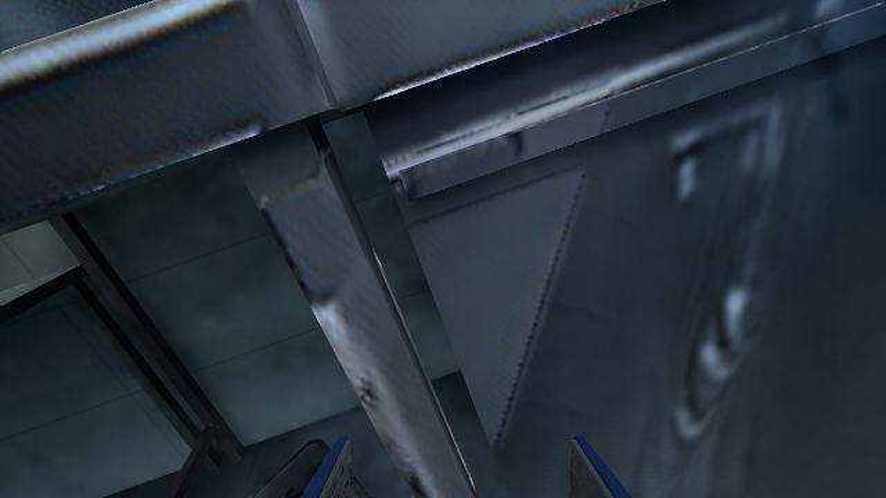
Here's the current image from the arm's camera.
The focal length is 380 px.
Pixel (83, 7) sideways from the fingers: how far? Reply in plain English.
15.6 cm to the left, approximately.
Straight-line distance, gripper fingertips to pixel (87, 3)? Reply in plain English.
24.6 cm from the fingertips.
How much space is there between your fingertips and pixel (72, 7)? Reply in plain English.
The fingertips are 24.6 cm from pixel (72, 7).
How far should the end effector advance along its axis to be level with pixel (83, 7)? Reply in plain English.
0.8 cm ahead.
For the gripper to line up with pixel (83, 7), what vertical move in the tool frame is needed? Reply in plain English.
Looks like 18.9 cm up.
